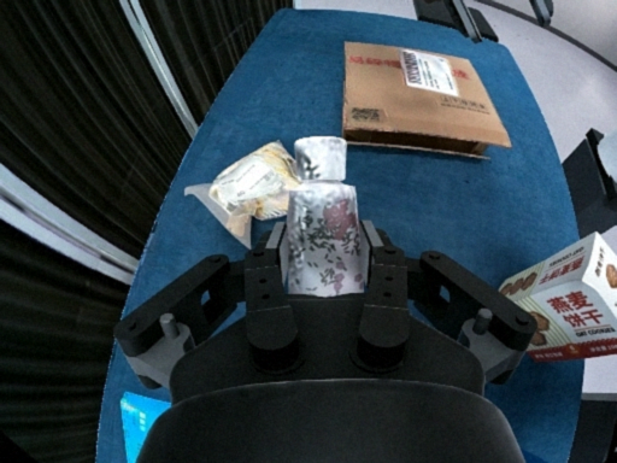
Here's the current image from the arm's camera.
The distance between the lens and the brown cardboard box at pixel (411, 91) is 29.6 cm.
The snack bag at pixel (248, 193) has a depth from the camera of 27.6 cm.
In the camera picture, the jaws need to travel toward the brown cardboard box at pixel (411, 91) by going up.
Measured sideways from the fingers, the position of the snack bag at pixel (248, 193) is 7.3 cm to the left.
